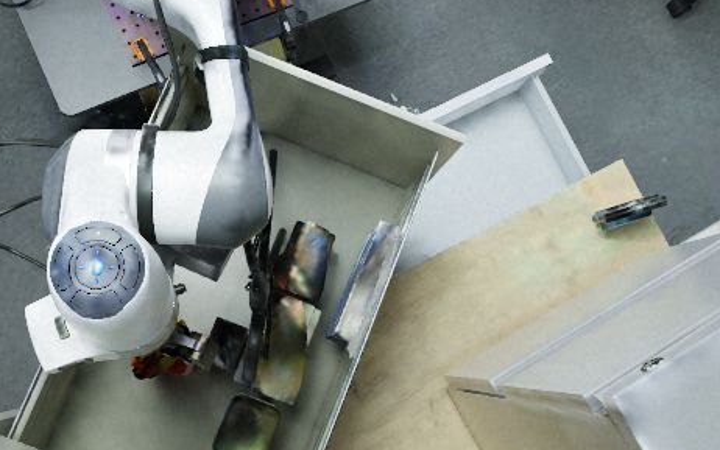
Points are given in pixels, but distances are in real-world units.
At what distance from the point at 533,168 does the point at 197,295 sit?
675mm

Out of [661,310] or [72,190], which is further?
[661,310]

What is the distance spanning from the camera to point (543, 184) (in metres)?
1.558

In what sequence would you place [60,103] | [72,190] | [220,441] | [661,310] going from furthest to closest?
[60,103] → [220,441] → [661,310] → [72,190]

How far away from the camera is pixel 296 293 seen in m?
1.080

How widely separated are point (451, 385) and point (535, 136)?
0.517 m

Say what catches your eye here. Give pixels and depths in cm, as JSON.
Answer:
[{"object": "dark green case", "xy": [245, 416], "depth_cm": 104.3}, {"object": "clear bag", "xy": [373, 253], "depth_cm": 106.4}]

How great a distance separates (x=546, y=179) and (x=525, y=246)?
21.1cm

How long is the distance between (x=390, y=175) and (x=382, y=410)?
373 mm

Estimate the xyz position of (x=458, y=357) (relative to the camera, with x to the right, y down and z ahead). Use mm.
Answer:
(154, 205, 1358)

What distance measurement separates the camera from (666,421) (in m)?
0.681

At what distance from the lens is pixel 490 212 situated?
153.9cm

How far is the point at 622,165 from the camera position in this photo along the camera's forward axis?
1437 millimetres

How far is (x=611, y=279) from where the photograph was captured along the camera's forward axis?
4.271ft

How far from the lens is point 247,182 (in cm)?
70.9

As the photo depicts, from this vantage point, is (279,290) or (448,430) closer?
(279,290)

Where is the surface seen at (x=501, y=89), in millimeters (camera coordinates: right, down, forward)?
(240, -230, 1487)

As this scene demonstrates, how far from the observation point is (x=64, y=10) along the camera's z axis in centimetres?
153.5
